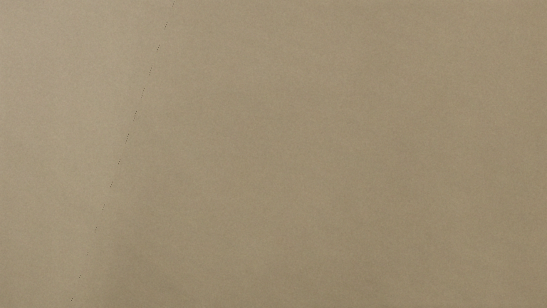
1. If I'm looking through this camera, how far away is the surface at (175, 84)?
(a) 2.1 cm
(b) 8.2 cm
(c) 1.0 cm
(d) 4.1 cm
b
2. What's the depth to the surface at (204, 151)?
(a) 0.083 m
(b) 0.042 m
a
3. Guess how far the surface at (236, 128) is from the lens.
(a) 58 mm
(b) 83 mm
b
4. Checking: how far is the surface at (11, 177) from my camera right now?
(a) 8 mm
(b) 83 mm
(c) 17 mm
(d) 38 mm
b
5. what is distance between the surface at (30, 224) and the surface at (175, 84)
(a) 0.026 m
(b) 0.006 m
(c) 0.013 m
a
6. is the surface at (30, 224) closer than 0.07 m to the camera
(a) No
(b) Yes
a
